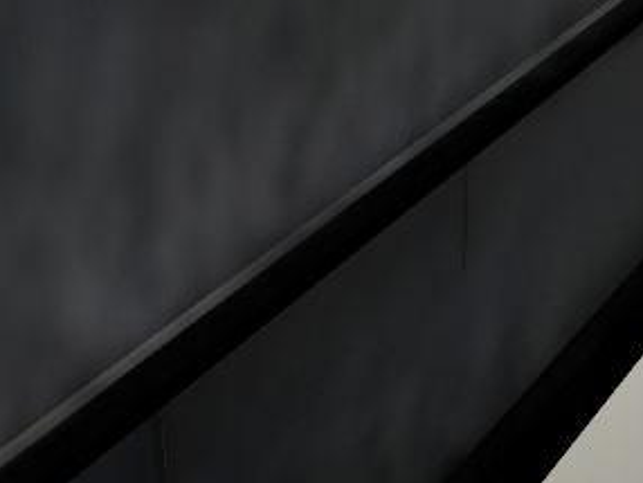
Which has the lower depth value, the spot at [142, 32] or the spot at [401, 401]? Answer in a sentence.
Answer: The closer one is the spot at [142, 32].
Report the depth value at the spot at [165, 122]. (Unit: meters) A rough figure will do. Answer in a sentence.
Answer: I'd estimate 2.5m.
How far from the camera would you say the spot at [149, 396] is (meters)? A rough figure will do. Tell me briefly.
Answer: Looks like 2.4m.
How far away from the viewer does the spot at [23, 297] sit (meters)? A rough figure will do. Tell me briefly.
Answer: Estimated at 2.2m.
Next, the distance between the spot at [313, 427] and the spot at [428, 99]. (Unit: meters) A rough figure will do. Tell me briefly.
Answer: Around 0.7m.
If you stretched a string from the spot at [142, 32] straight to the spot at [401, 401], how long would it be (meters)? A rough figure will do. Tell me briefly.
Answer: Estimated: 1.4m.
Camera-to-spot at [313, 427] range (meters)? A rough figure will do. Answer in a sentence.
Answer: The spot at [313, 427] sits about 3.2m away.
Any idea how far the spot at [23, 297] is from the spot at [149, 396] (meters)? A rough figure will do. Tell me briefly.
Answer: Close to 0.3m.
